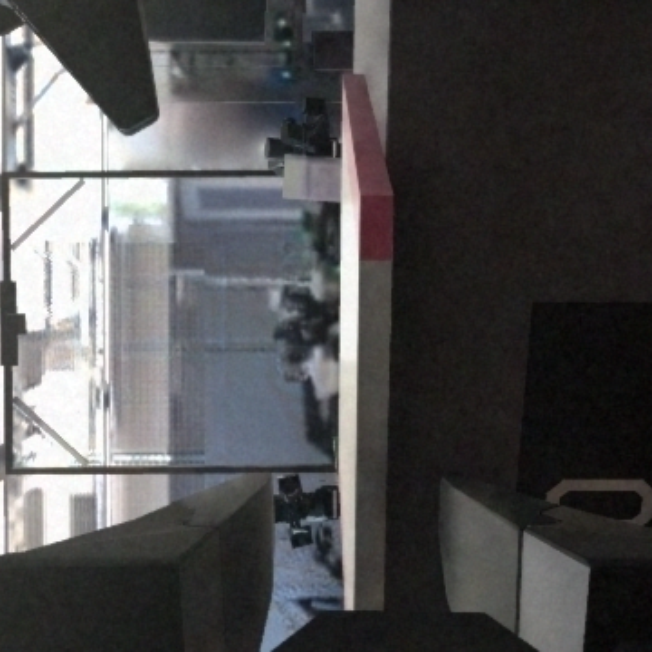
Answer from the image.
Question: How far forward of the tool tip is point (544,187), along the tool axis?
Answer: 2.1 cm

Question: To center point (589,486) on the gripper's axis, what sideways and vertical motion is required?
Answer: 4.2 cm to the right and 1.3 cm down

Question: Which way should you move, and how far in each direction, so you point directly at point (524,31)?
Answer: 2.4 cm to the right and 7.1 cm up

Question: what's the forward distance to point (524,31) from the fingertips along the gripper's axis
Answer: 1.8 cm

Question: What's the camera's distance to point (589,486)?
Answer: 23.4 cm

